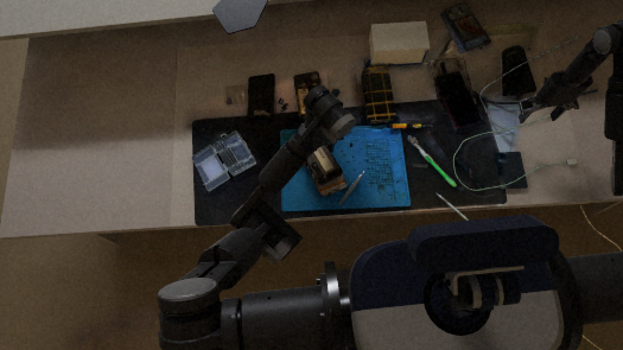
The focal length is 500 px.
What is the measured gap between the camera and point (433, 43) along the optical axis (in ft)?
4.838

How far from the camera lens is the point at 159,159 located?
4.499ft

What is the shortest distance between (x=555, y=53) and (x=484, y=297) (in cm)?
114.2

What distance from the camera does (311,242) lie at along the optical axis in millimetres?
2052

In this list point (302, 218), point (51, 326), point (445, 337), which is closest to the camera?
point (445, 337)

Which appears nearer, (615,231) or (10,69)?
(615,231)

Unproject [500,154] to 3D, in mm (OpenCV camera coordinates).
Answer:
(503, -54, 1342)

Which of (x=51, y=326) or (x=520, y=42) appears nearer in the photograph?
(x=520, y=42)

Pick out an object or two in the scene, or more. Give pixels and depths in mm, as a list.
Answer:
- black desk mat (420, 197): 1317 mm
- red edged phone (458, 99): 1393 mm
- dark flat rectangle (508, 172): 1325 mm
- clear plastic case (210, 160): 1358 mm

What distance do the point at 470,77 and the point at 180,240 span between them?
51.31 inches

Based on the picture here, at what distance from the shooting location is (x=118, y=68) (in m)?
1.472

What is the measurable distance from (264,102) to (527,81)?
747 millimetres

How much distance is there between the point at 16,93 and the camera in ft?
7.606

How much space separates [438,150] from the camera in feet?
4.461

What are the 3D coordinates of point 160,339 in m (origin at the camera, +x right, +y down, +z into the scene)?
(-0.225, 0.247, 0.744)

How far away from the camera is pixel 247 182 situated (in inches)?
52.81

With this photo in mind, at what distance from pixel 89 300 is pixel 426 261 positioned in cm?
181.5

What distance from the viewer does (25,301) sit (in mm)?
1996
